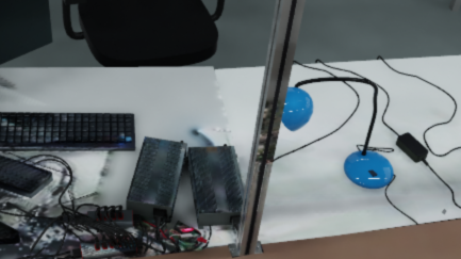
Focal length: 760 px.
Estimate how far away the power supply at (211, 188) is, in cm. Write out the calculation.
True span ≈ 13.1 cm
Endpoints: (192, 192), (242, 184)
Span in the image = √((242 - 192)² + (192 - 184)²) = 51 px
Distance from the camera = focal length · true span / span in the image = 760 · 13.1 / 51 = 195.2 cm
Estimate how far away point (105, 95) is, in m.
2.179
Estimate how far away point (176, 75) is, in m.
2.282
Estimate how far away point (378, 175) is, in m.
2.112
